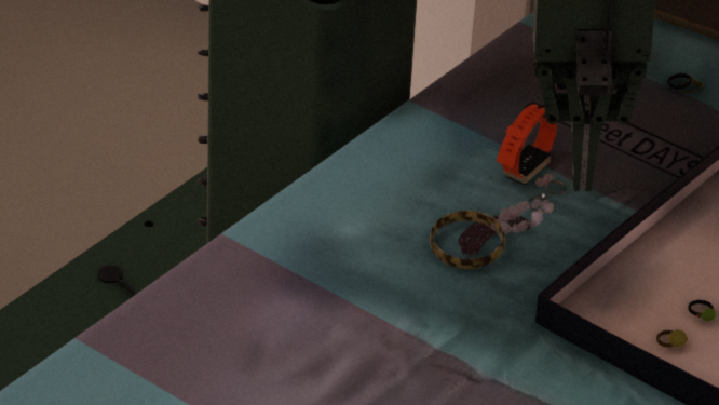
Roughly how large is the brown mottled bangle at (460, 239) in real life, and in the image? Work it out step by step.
Actual size ≈ 6.3 cm
Edge pixels: (429, 239), (504, 239)
Size in the image = 504 - 429 = 75 px
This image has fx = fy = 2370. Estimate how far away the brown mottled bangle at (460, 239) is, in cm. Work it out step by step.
Depth = focal length · actual size / size in the image = 2370 · 6.3 / 75 = 199.1 cm
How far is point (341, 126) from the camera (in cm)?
215.7
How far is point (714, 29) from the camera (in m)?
2.253
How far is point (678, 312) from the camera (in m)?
1.933
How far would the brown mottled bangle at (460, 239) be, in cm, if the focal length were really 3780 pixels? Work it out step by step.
Depth = focal length · actual size / size in the image = 3780 · 6.3 / 75 = 317.5 cm
